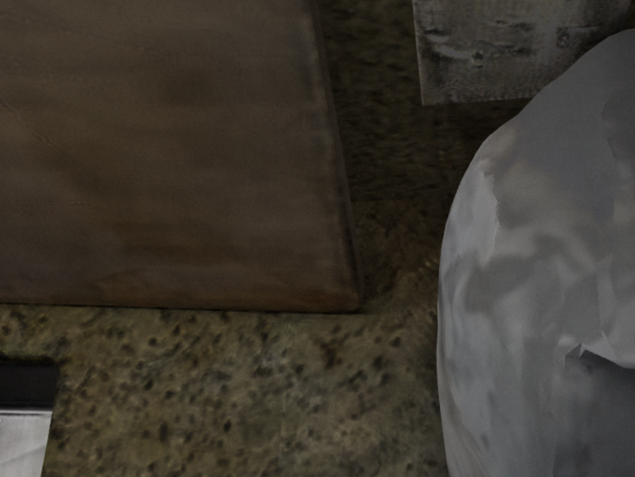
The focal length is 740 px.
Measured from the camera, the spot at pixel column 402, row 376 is 54 cm away.
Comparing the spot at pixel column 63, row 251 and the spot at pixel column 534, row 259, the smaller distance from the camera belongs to the spot at pixel column 534, row 259.
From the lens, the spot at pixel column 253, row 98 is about 39 cm away.
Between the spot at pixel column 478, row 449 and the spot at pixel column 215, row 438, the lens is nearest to the spot at pixel column 478, row 449.
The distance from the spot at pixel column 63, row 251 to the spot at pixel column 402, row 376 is 26 cm.
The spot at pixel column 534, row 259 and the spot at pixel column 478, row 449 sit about 13 cm from each other.
